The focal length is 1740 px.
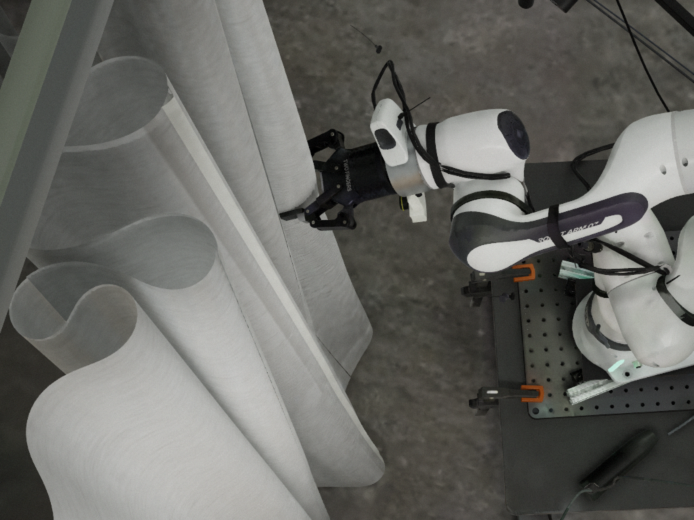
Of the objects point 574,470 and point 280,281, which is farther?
point 574,470

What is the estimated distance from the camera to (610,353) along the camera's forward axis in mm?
2785

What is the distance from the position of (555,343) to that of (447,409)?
82.1 cm

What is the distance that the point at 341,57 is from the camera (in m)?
3.89

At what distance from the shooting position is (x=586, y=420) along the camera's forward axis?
9.483ft

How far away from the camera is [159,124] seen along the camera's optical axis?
1296 millimetres

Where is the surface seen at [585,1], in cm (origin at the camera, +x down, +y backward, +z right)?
(-58.3, -391.1, 53.6)

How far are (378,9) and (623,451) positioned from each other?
1.44 metres

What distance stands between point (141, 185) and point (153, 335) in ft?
0.47

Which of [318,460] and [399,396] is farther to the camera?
[399,396]

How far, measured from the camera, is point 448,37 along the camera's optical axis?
153.33 inches

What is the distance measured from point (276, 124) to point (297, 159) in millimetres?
183

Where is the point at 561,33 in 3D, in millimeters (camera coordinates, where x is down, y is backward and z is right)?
(-508, -3894, 480)

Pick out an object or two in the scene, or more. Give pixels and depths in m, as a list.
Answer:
- black cylinder (637, 453): 2.837 m

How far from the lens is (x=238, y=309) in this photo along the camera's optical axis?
1.44 m

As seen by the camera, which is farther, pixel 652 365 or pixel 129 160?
pixel 652 365

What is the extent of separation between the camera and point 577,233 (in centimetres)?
226.8

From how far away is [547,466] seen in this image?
2.88 m
